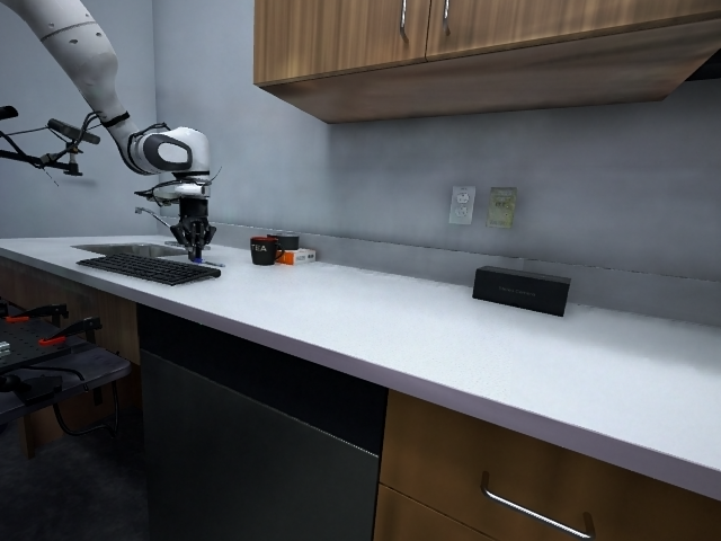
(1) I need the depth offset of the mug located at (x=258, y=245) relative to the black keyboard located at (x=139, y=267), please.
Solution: About 213 mm.
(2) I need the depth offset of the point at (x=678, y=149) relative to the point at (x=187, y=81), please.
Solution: About -707 mm.
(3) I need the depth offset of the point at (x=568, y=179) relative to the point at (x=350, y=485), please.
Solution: About 328 mm.
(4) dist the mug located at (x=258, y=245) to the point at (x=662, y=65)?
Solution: About 1014 mm.
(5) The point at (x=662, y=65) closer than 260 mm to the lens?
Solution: No.
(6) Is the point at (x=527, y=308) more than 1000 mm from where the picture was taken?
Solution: No.
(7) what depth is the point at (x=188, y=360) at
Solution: About 632 mm.
